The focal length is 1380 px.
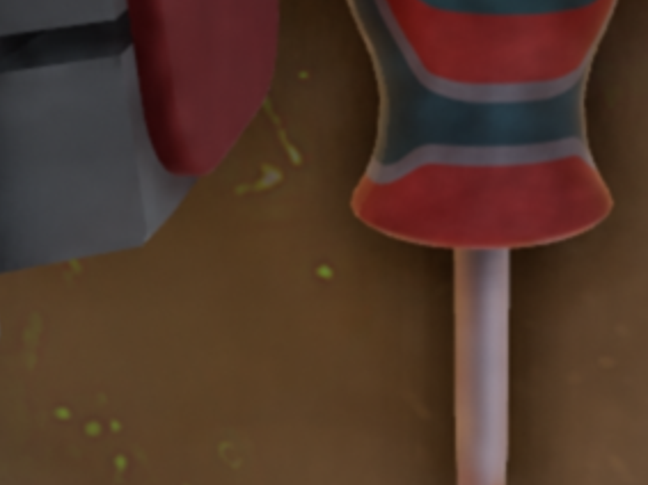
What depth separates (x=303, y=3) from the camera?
0.16 metres

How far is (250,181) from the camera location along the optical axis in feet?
0.53

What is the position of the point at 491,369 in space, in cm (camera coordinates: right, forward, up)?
(1.8, 14.9, -1.4)

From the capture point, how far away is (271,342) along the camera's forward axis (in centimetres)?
16.6

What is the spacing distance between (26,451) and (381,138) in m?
0.06

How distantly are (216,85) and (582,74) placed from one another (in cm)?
4.0

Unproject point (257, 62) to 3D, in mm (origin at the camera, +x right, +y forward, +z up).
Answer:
(-6, 128, 16)

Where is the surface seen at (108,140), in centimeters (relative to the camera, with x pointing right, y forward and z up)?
(-1.6, 10.6, 0.8)

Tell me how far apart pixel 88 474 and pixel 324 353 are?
33 millimetres

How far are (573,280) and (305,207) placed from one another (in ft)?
0.11

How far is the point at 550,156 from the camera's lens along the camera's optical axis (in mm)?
135

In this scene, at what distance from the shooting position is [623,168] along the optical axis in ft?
0.52

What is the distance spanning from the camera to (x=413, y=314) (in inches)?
6.46

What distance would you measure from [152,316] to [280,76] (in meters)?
0.03

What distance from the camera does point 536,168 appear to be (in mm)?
135

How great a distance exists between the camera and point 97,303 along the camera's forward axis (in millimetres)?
168

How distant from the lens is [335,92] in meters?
0.16
